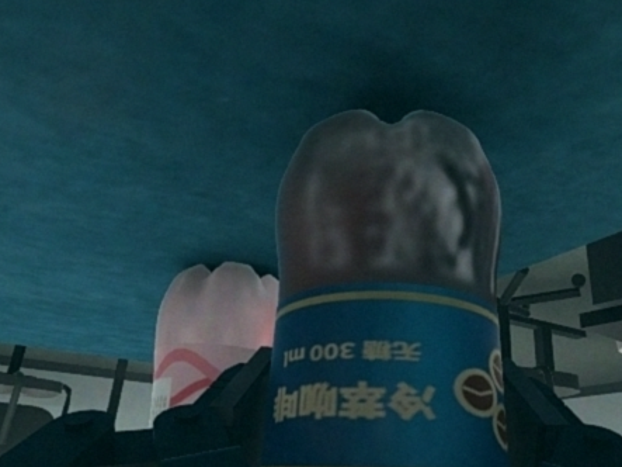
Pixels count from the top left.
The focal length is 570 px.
### Under 20 centimetres from the camera, the surface at x=347, y=312? Yes or no?
Yes

### How far do you reckon the surface at x=511, y=439 is from the surface at x=546, y=6? Round it.
Somewhere around 10 centimetres.

### Need depth of the surface at x=472, y=21 from the camera. Round it.
About 13 centimetres from the camera.

### Compute the depth of the surface at x=511, y=439 in camera coordinates. Round it.
It's roughly 12 centimetres from the lens.

